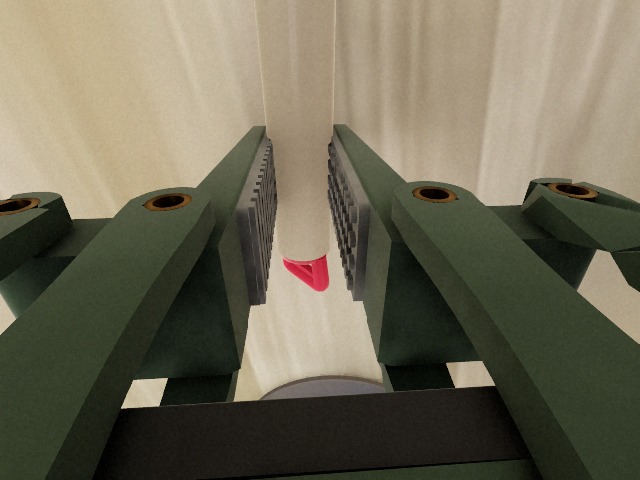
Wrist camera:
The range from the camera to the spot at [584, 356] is 2 cm.
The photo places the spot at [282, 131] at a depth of 9 cm.
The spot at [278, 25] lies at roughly 8 cm from the camera.
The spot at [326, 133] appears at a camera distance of 10 cm.
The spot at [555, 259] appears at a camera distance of 5 cm.
